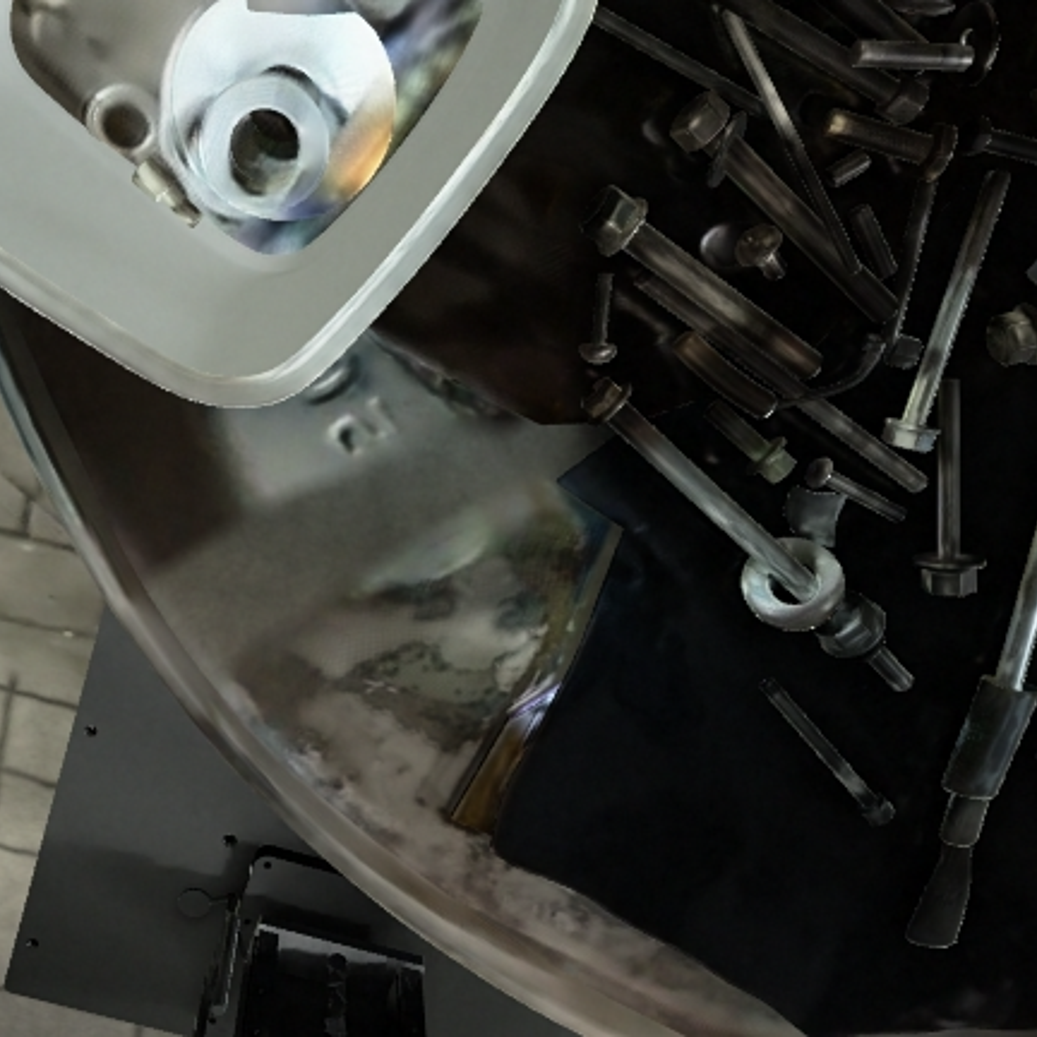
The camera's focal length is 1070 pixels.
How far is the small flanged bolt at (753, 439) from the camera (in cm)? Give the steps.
Actual size ~ 1.9 cm
Edges: (729, 408), (783, 477)
Apparent size = sqrt((783 - 729)**2 + (477 - 408)**2) = 88 px
Depth = focal length * actual size / apparent size = 1070 * 1.9 / 88 = 23.1 cm
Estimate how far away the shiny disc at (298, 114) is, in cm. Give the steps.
Actual size ~ 4.4 cm
Edges: (170, 100), (393, 125)
Apparent size = sqrt((393 - 170)**2 + (125 - 100)**2) = 224 px
Depth = focal length * actual size / apparent size = 1070 * 4.4 / 224 = 21.0 cm
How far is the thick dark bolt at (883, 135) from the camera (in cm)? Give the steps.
Actual size ~ 2.5 cm
Edges: (825, 116), (950, 157)
Apparent size = sqrt((950 - 825)**2 + (157 - 116)**2) = 132 px
Depth = focal length * actual size / apparent size = 1070 * 2.5 / 132 = 20.3 cm
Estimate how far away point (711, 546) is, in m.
0.25
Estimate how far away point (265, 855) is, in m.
0.88
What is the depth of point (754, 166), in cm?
21.2
